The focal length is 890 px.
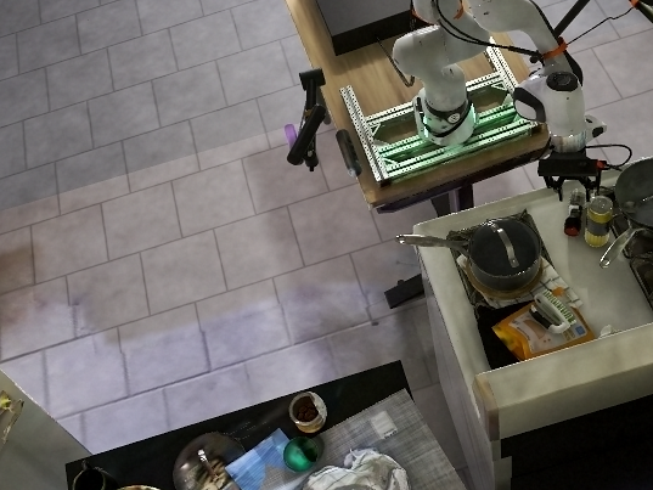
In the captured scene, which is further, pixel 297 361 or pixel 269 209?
pixel 269 209

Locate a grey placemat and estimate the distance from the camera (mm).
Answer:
(375, 431), 2180 mm

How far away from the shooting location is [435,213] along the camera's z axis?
3.396 metres

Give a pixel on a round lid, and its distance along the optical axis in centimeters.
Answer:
(192, 462), 220.2 centimeters

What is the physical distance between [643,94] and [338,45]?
1388 mm

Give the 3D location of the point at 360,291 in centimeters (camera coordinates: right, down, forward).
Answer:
(12.5, 16.9, 327.0)

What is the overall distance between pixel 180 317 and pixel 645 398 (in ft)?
6.303

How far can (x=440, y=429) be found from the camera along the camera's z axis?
2.933 meters

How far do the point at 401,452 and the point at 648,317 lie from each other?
65.7 centimetres

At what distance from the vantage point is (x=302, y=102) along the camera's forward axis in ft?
12.548

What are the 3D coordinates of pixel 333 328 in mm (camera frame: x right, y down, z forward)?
(26, 301, 3206)

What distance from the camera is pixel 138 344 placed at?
331.5cm

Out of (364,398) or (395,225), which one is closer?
(364,398)

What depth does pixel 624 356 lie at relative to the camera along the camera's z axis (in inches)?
67.55

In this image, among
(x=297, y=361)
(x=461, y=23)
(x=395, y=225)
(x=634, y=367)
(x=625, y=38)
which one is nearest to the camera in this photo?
(x=634, y=367)

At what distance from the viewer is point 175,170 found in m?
3.742

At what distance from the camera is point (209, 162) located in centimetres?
373.4

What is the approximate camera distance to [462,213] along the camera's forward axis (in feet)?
7.463

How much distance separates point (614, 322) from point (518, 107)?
545 millimetres

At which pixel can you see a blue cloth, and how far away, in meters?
(251, 480), 2.161 meters
